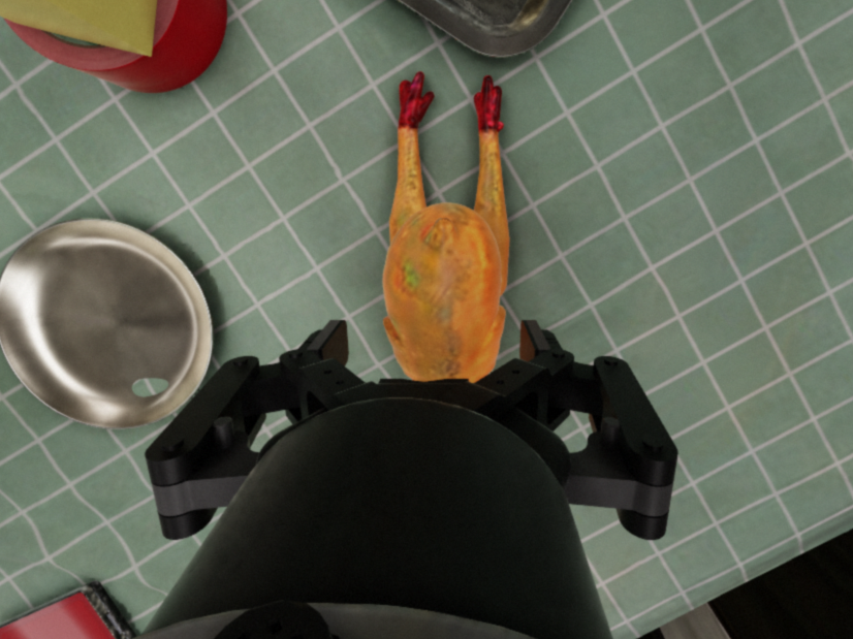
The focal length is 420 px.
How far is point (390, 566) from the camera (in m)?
0.05
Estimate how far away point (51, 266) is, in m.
0.27
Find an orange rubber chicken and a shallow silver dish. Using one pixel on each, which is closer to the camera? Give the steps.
Orange rubber chicken: pixel (457, 256), depth ≈ 20.8 cm
Shallow silver dish: pixel (72, 298), depth ≈ 27.9 cm
Depths: 20.8 < 27.9
Closer: orange rubber chicken
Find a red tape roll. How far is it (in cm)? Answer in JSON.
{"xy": [189, 10], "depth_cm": 22.3}
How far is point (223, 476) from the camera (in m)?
0.11
